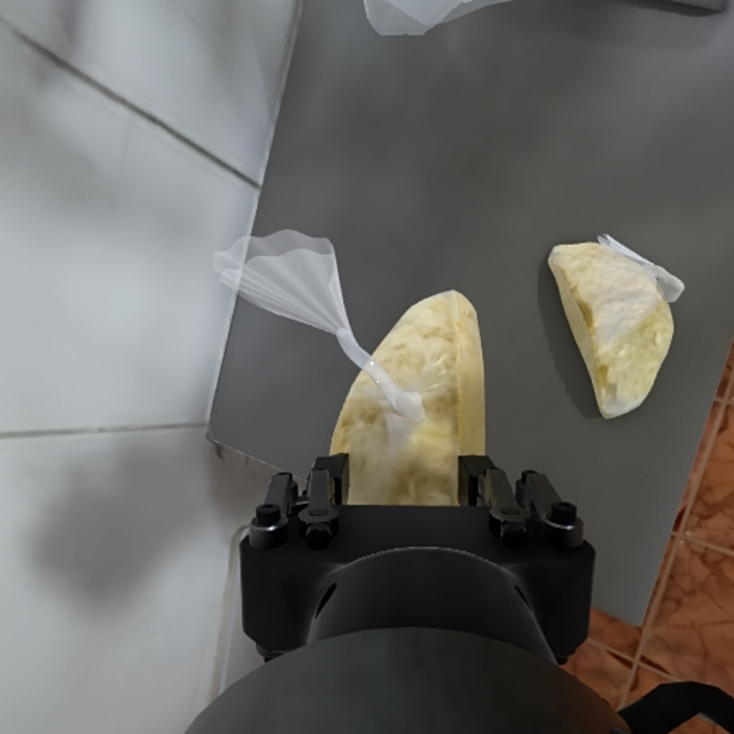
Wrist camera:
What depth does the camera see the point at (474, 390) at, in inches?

8.3 inches

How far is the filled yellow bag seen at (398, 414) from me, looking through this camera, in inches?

8.0 inches

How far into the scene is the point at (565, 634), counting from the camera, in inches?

4.3 inches

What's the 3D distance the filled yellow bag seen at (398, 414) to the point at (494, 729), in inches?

6.6 inches

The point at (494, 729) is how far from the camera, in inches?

1.4 inches

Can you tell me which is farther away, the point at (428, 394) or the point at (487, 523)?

the point at (428, 394)

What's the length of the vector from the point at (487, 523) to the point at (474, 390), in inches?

3.5 inches

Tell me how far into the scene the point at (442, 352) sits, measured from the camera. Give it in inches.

8.3 inches

